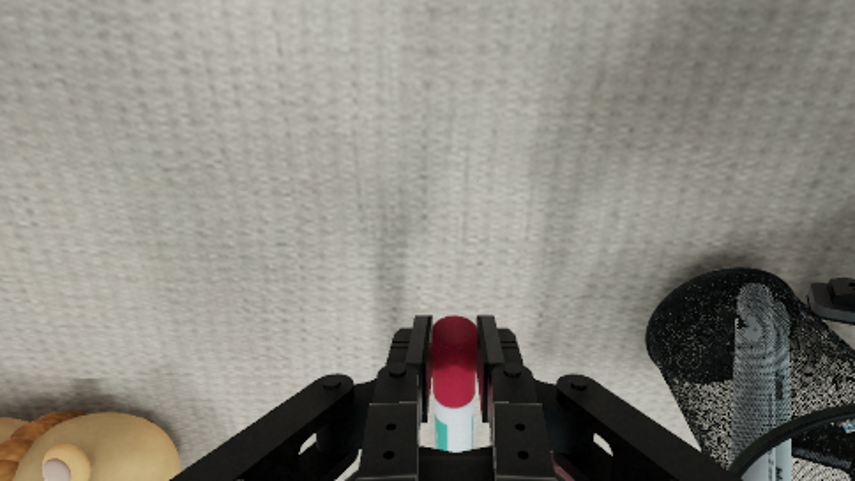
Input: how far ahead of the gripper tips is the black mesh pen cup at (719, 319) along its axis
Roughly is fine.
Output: Around 5 centimetres
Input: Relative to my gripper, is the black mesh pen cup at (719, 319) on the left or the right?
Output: Right
